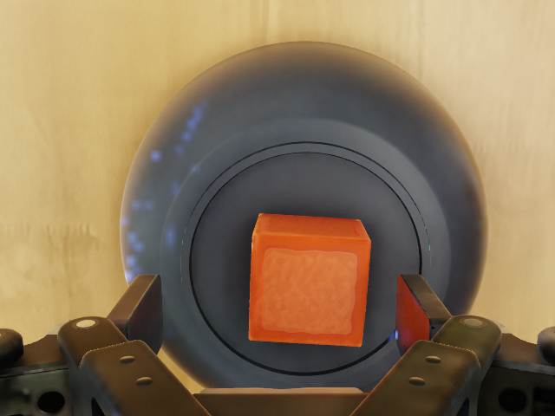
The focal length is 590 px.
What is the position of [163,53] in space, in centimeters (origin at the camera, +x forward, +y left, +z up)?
(26.6, 5.1, 7.0)

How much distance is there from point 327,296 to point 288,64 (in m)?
0.09

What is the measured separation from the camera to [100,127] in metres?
0.27

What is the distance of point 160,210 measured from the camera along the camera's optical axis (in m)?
0.22

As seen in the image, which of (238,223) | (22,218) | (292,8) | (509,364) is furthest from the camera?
(22,218)

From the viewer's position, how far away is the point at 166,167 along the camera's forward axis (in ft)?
0.71

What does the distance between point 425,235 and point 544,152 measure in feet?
0.32

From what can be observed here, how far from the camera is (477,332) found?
0.12 m

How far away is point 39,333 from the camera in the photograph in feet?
0.96

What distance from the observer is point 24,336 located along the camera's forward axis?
295mm

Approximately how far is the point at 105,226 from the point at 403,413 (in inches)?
8.75

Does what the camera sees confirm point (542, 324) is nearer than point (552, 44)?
No

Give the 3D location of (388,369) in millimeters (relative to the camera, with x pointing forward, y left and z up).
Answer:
(224, -42, -61)

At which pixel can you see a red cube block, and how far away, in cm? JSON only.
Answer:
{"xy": [325, 290], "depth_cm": 18.7}

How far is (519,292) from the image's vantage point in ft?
0.93

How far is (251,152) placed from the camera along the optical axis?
209mm

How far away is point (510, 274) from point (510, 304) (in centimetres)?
1.5

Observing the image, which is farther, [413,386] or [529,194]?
[529,194]
